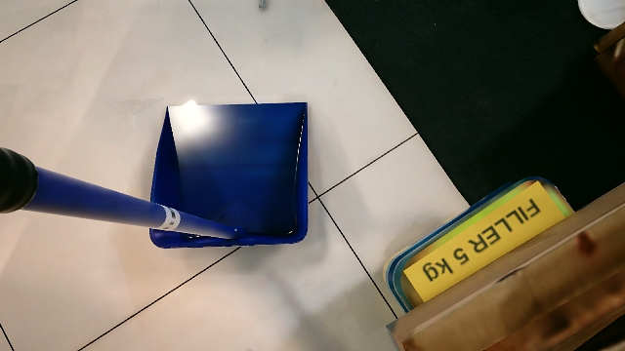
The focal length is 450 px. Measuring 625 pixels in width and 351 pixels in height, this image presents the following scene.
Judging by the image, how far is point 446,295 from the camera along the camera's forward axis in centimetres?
51.5

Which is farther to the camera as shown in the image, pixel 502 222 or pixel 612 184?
pixel 612 184

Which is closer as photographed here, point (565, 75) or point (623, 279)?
point (623, 279)

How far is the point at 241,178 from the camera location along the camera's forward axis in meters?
0.838

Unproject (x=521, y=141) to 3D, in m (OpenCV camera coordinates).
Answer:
(0.405, -0.065, 0.860)

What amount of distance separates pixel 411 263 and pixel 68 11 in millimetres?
826

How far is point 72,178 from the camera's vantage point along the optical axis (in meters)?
0.210

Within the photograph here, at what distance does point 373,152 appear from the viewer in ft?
2.803

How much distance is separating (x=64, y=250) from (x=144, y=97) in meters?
0.317

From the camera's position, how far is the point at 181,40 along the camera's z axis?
88.7 centimetres

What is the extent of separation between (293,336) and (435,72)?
1.874 feet

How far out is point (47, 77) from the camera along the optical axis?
86.9 cm

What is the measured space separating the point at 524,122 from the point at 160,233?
70.7cm

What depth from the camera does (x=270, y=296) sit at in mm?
806

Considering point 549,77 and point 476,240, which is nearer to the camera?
point 476,240

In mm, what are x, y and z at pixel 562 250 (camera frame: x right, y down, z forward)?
(257, 77, 456)

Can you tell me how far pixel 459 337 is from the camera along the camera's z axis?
0.447 meters
